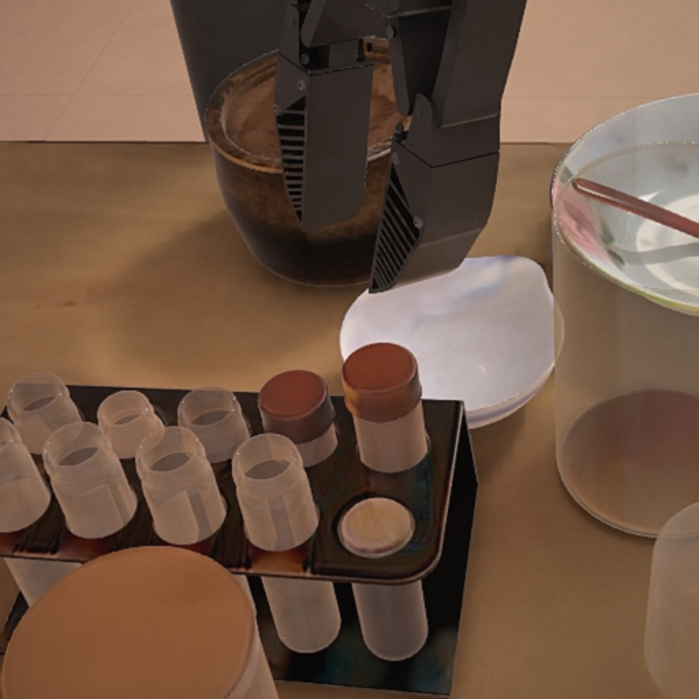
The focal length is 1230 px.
what is distance of the point at 526,412 to the camera
[cm] Answer: 63.7
Depth-wise, the capped tube located at 381,452 or the point at 340,40: which comes first? Answer: point at 340,40
How far is it from the point at 500,650 over to the capped tube located at 381,452? [cm] Answer: 10.8
Judging from the image, how far is the point at 520,564 from the point at 340,40? [cm] Answer: 26.4
which is nearer, the point at 284,213 or the point at 520,564 Answer: point at 520,564
camera to the point at 385,690 distance pls
[cm] Answer: 52.9
Depth estimate for the point at 500,650, please. [cm] Answer: 53.8
From the camera, how far is the point at 597,539? [cm] Answer: 57.4
